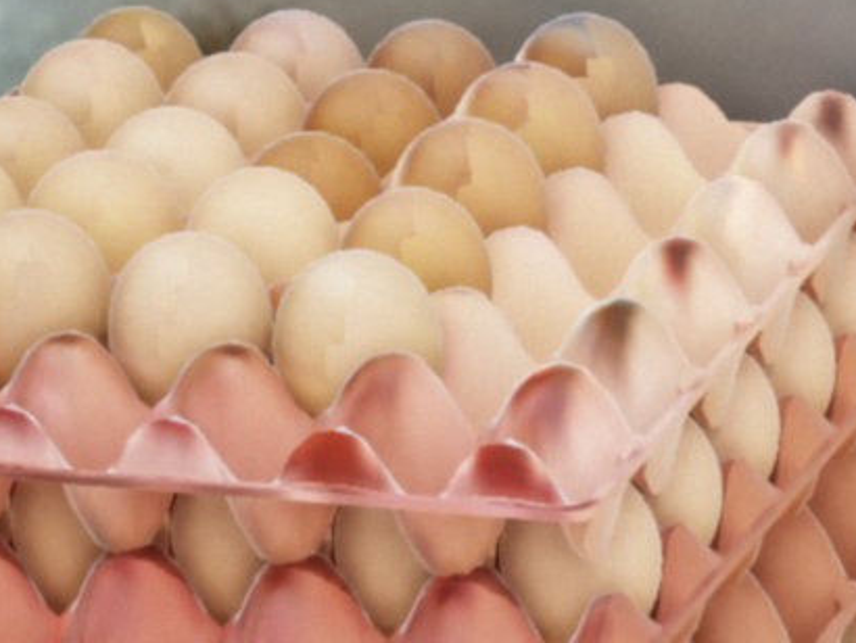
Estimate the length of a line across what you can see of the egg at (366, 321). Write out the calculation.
Real size: about 4.4 cm
Endpoints: (273, 351), (432, 301)
Size in the image = sqrt((432 - 273)^2 + (351 - 301)^2) = 167 px
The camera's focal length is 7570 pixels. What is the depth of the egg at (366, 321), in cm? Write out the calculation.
Distance from the camera = focal length * real size / size in the image = 7570 * 4.4 / 167 = 199.4 cm
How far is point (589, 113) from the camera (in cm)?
212.9
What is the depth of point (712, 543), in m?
2.03
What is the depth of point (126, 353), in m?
2.01
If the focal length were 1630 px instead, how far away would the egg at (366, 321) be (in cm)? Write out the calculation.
Distance from the camera = focal length * real size / size in the image = 1630 * 4.4 / 167 = 42.9 cm
